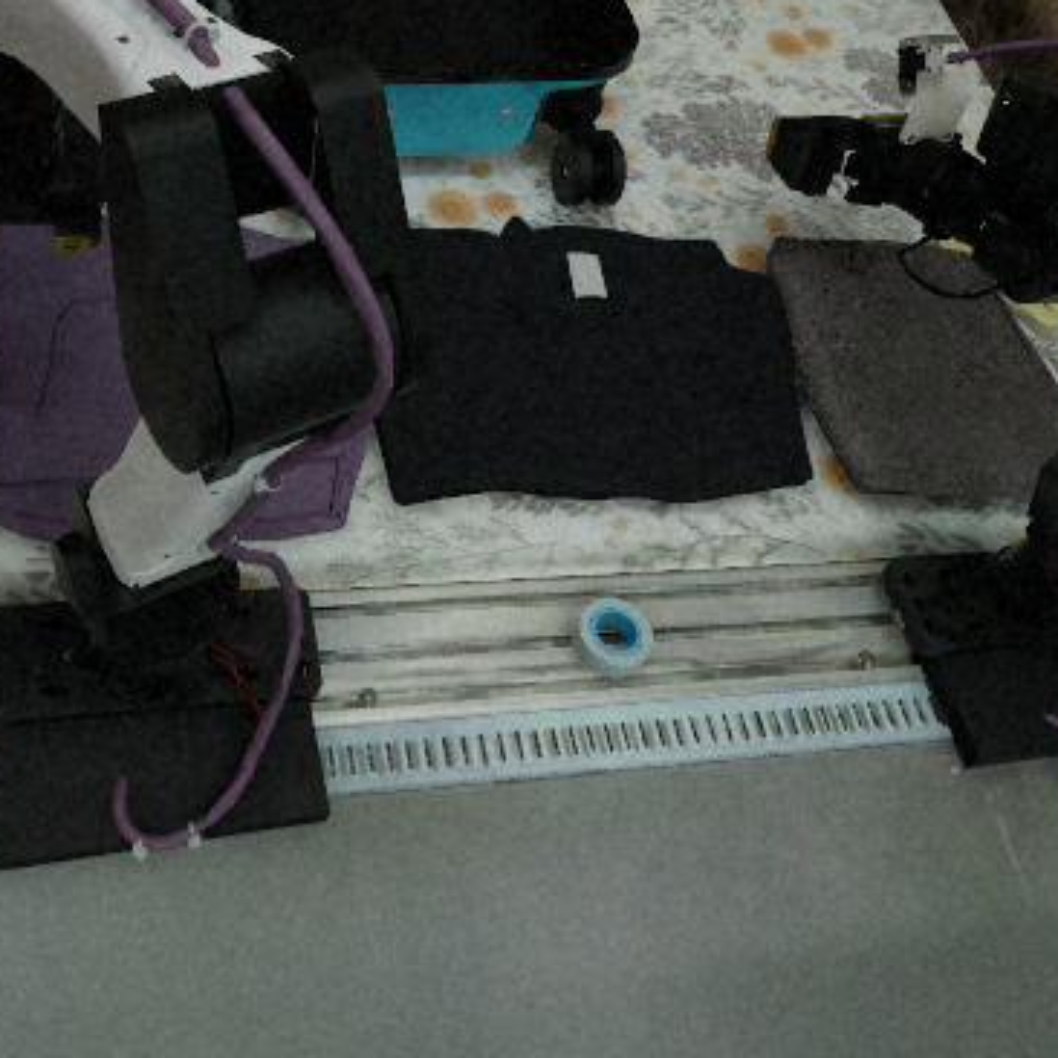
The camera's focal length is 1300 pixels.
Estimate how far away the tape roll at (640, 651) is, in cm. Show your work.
Real size ≈ 4.8 cm
Edge pixels: (581, 614), (644, 661)
Size in pixels = √((644 - 581)² + (661 - 614)²) = 79 px
Distance from the camera = focal length · real size / size in pixels = 1300 · 4.8 / 79 = 79.0 cm
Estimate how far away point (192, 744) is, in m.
0.739
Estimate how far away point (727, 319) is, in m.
1.012
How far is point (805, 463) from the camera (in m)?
0.943
